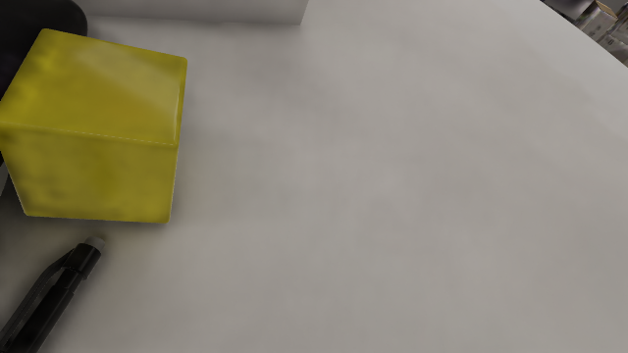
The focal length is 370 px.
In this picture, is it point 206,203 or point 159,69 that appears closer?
point 159,69

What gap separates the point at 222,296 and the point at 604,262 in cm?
25.1

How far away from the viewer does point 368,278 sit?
17.0 centimetres

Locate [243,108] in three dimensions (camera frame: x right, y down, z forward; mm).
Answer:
(-41, -40, 215)

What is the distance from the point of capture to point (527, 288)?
0.203m

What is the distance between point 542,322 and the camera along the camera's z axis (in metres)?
0.191

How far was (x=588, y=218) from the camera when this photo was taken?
272 millimetres

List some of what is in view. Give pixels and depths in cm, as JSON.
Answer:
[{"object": "yellow block", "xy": [57, 113], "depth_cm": 11.0}]

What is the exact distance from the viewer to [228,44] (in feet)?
0.824

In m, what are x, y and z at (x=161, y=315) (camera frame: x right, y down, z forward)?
(-0.054, 0.049, 0.130)

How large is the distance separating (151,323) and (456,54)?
377 mm

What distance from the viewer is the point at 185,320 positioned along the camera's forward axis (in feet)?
0.433

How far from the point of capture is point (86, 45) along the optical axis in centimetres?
13.2

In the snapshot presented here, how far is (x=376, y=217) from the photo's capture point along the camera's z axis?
0.197 m

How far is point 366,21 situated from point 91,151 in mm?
309

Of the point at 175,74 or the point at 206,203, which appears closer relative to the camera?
the point at 175,74

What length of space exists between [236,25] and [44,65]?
0.172m

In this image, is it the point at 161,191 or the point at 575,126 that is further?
the point at 575,126
